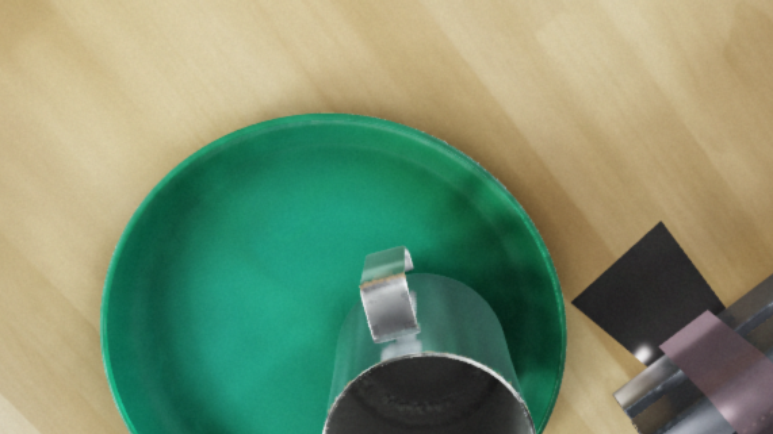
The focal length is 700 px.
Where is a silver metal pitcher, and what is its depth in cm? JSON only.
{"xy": [395, 404], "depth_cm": 30.1}
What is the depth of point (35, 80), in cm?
27.7
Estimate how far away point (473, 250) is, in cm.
28.6
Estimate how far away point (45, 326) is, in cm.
30.1
